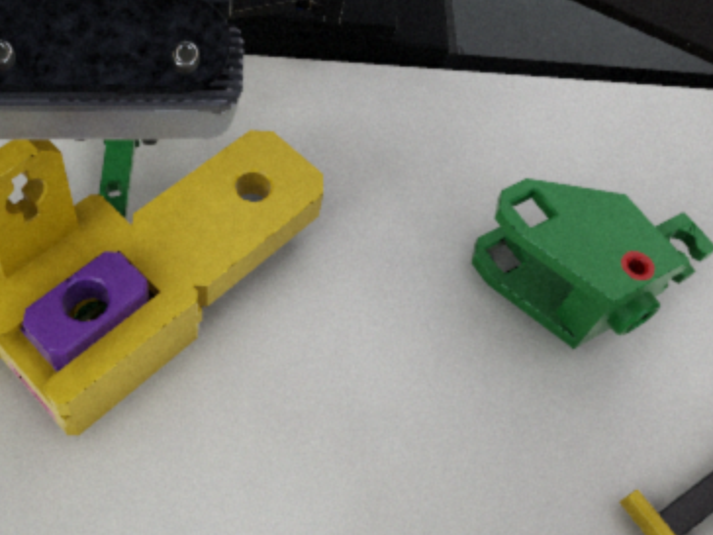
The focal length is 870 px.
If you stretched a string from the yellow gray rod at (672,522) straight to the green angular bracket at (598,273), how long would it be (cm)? About 9.4 cm apart.
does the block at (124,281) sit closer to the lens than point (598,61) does yep
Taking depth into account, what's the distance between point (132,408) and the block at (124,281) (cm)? They're about 5.4 cm apart.
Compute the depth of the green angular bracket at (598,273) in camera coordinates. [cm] It's roughly 34.7 cm from the lens.
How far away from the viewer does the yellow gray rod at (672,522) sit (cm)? I'd estimate 33.9 cm.
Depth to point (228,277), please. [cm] Point (228,277) sits about 34.1 cm away.
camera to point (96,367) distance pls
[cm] 30.7 cm, roughly.
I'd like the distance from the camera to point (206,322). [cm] Approximately 36.0 cm.
